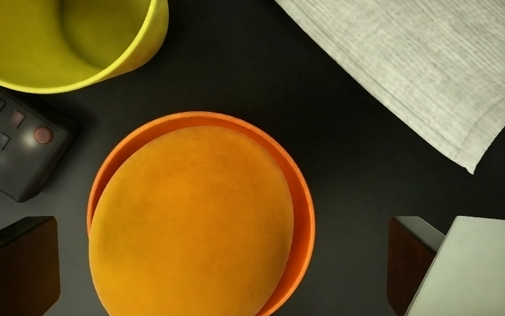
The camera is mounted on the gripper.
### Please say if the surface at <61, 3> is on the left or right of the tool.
Left

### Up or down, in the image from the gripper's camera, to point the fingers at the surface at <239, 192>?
Up

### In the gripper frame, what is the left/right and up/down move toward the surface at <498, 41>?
Right: 128 mm, up: 64 mm

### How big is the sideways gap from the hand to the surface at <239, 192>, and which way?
Right: 3 mm

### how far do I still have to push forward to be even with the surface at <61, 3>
114 mm

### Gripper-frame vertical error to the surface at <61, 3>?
Up: 83 mm

